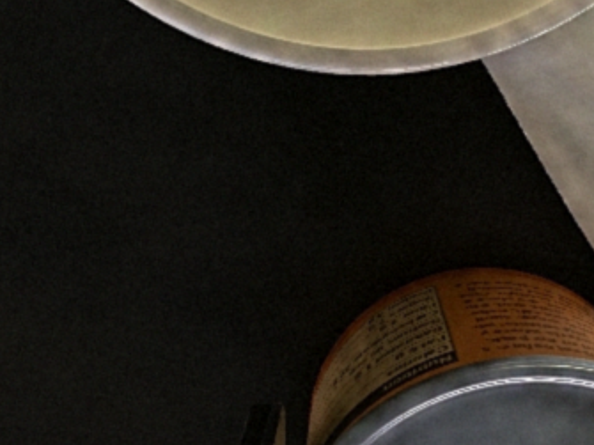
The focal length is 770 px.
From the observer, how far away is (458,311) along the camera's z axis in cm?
15.3

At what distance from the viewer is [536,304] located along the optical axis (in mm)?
155

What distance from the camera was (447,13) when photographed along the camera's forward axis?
12.3 cm

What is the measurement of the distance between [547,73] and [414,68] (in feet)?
0.224

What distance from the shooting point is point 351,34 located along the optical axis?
12.0cm

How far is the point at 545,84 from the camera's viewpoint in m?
0.164

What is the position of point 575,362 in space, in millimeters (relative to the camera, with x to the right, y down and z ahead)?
(45, 23, 120)

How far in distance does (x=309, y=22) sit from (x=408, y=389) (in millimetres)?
60

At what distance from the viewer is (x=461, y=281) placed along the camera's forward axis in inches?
6.76

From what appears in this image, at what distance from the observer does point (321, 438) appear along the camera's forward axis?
0.145m

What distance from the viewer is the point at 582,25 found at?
16.0 centimetres

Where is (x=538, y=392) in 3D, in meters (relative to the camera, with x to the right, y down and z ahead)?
(0.040, 0.028, 0.122)

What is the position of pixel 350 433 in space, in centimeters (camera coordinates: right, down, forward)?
(0.9, 3.5, 12.5)

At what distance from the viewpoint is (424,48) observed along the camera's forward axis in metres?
0.106
